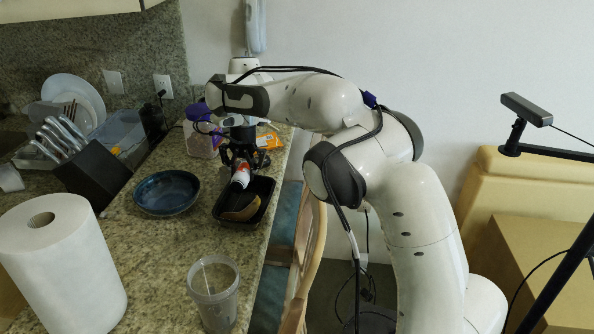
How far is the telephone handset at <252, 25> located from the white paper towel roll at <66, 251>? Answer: 1016 mm.
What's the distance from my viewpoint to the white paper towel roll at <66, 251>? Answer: 600 mm.
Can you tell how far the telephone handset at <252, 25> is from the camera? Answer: 1331 mm.
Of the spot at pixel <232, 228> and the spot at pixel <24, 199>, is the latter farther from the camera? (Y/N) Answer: Y.
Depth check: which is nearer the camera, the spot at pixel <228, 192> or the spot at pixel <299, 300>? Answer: The spot at pixel <299, 300>.
